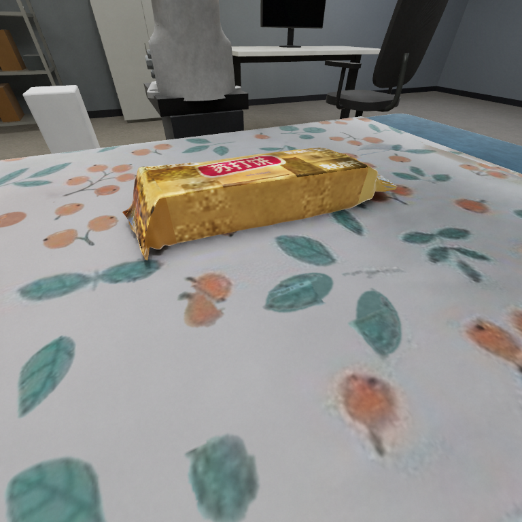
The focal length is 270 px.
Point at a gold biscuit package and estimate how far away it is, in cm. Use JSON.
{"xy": [217, 201], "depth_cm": 18.2}
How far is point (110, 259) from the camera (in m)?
0.18
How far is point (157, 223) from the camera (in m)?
0.17
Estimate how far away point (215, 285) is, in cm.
16.1
